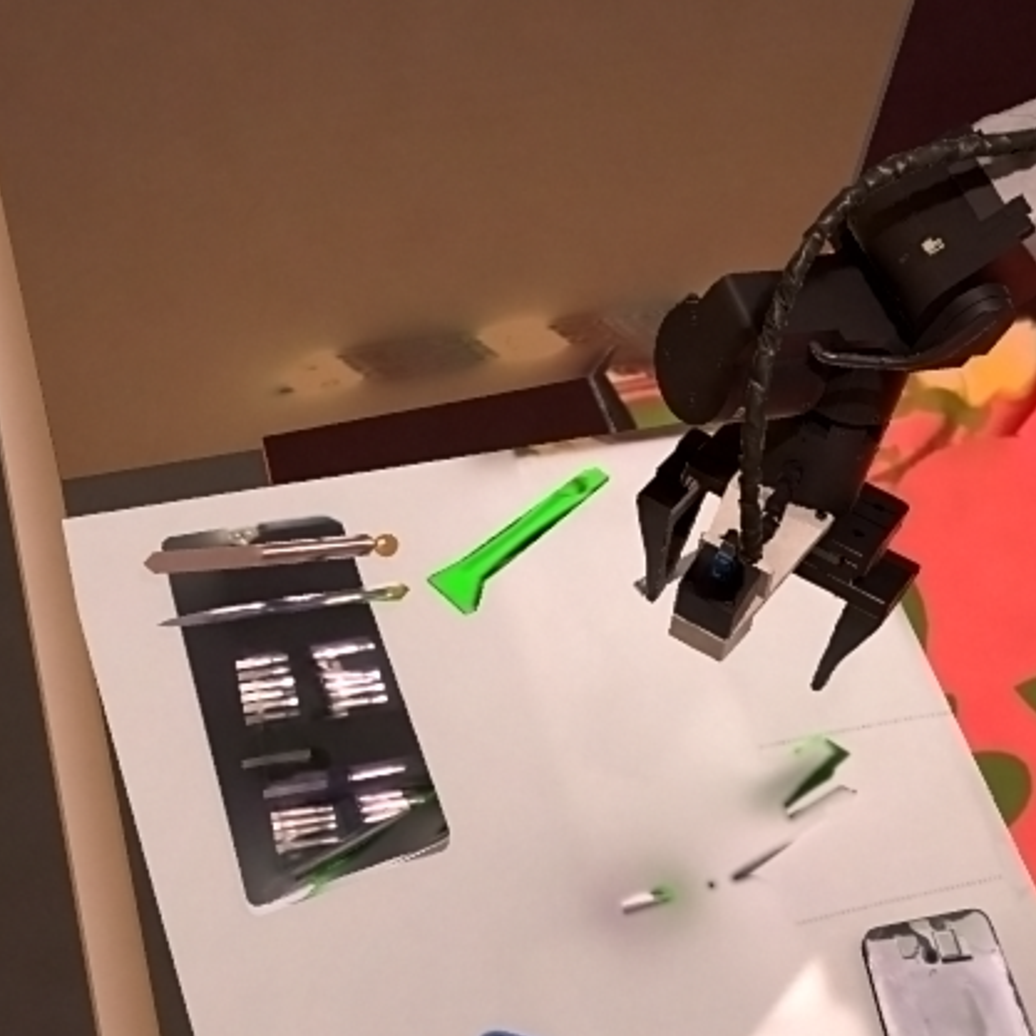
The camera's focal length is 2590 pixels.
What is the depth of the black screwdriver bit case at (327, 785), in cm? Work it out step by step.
Physical size ≈ 15.6 cm
Opposite edges: (286, 613), (351, 884)
Size in the image = √((351 - 286)² + (884 - 613)²) = 279 px
Distance = focal length × physical size / size in the image = 2590 × 15.6 / 279 = 144.8 cm
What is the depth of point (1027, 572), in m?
1.671
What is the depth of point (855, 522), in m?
1.251
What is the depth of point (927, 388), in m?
1.744
